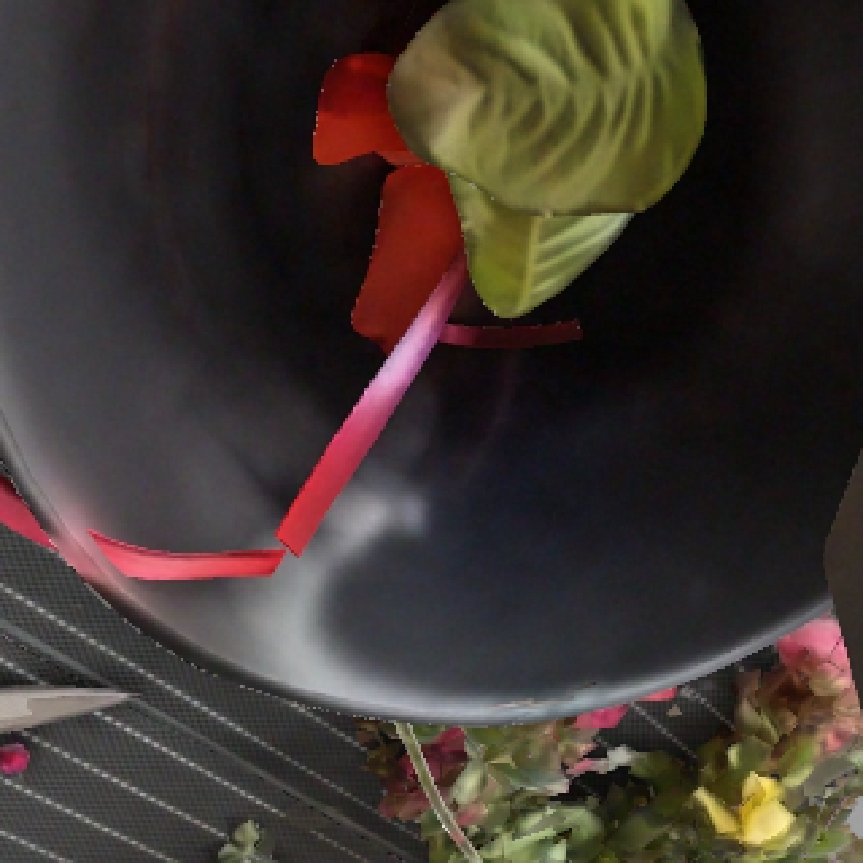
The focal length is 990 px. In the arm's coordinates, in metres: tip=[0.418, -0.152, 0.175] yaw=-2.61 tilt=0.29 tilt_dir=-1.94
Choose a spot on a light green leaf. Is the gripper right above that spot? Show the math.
Light green leaf: pixel (505, 249)
Where the gripper would land: (201, 132)
Error right in the picture: about 0.069 m
Error up in the picture: about -0.025 m
Picture right, in the arm's axes = (cos(yaw), sin(yaw)) = (cos(-2.61), sin(-2.61)) = (-0.862, -0.507)
Picture up, in the arm's axes = (-sin(yaw), cos(yaw)) = (0.507, -0.862)
Move = error right * picture right + error up * picture up = 0.069 * (-0.862, -0.507) + (-0.025) * (0.507, -0.862) = (-0.072, -0.013) m
Goal = tip + move = (0.418, -0.152) + (-0.072, -0.013) = (0.346, -0.165) m
Length of the move = sqrt((-0.072)^2 + (-0.013)^2) = 0.073 m
Lined up (within 0.02 m)? 0.073 >= 0.02, so no
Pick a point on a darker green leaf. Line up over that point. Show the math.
Darker green leaf: pixel (632, 82)
Where the gripper would land: (201, 132)
Error right in the picture: about 0.096 m
Error up in the picture: about 0.012 m
Picture right, in the arm's axes = (cos(yaw), sin(yaw)) = (cos(-2.61), sin(-2.61)) = (-0.862, -0.507)
Picture up, in the arm's axes = (-sin(yaw), cos(yaw)) = (0.507, -0.862)
Move = error right * picture right + error up * picture up = 0.096 * (-0.862, -0.507) + 0.012 * (0.507, -0.862) = (-0.077, -0.059) m
Goal = tip + move = (0.418, -0.152) + (-0.077, -0.059) = (0.341, -0.211) m
Length of the move = sqrt((-0.077)^2 + (-0.059)^2) = 0.097 m
Lined up before moving (within 0.02 m)? 0.097 >= 0.02, so no
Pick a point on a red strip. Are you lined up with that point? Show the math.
Red strip: pixel (400, 262)
Where the gripper would land: (201, 132)
Error right in the picture: about 0.045 m
Error up in the picture: about -0.030 m
Picture right, in the arm's axes = (cos(yaw), sin(yaw)) = (cos(-2.61), sin(-2.61)) = (-0.862, -0.507)
Picture up, in the arm's axes = (-sin(yaw), cos(yaw)) = (0.507, -0.862)
Move = error right * picture right + error up * picture up = 0.045 * (-0.862, -0.507) + (-0.030) * (0.507, -0.862) = (-0.054, 0.003) m
Goal = tip + move = (0.418, -0.152) + (-0.054, 0.003) = (0.364, -0.149) m
Length of the move = sqrt((-0.054)^2 + 0.003^2) = 0.054 m
Lined up (within 0.02 m)? 0.054 >= 0.02, so no
